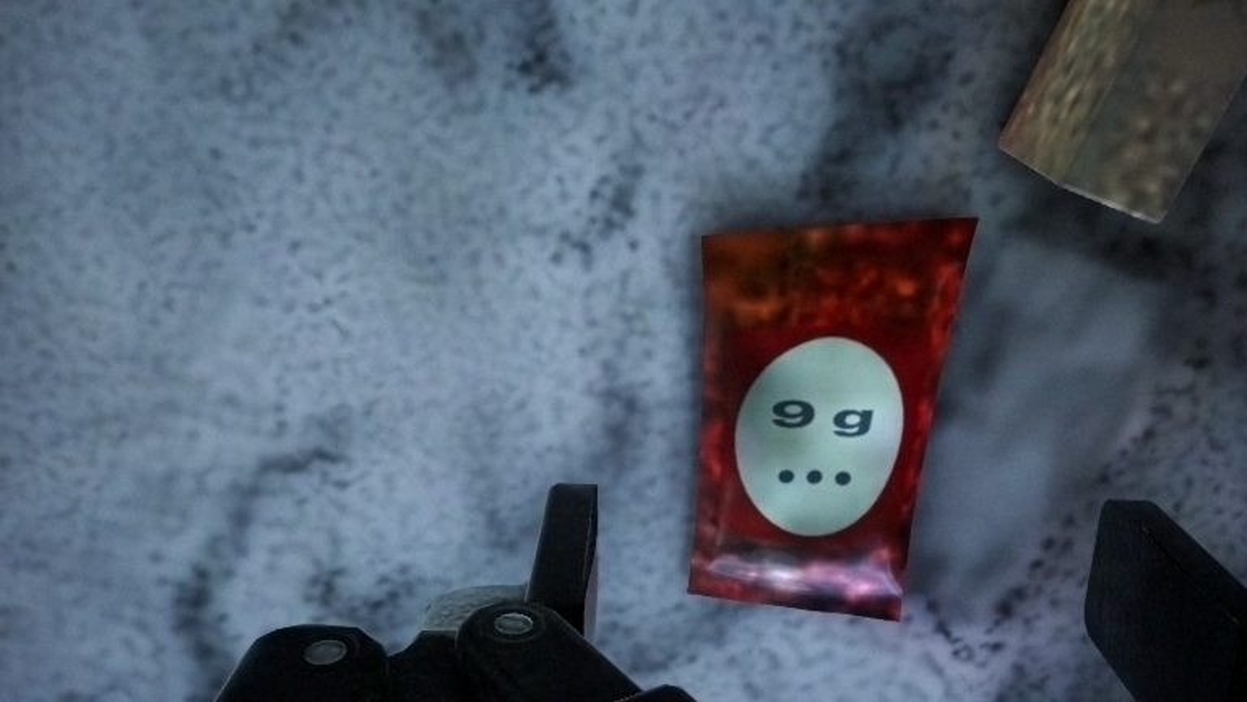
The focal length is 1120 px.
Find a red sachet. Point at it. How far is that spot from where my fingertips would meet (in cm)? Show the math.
Where the fingertips would meet: pixel (834, 526), depth ≈ 17.0 cm
Red sachet: pixel (778, 364), depth ≈ 16.5 cm
Ahead = object depth − fingertip depth = 16.5 − 17.0 = -0.5 cm
Right of the fingertips ≈ -0.9 cm
Down from the fingertips ≈ -2.5 cm
Distance = √(ahead² + right² + down²) = √((-0.5)² + (-0.9)² + (-2.5)²) = 2.7 cm
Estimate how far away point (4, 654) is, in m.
0.191
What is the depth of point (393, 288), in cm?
16.7
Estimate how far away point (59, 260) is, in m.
0.165
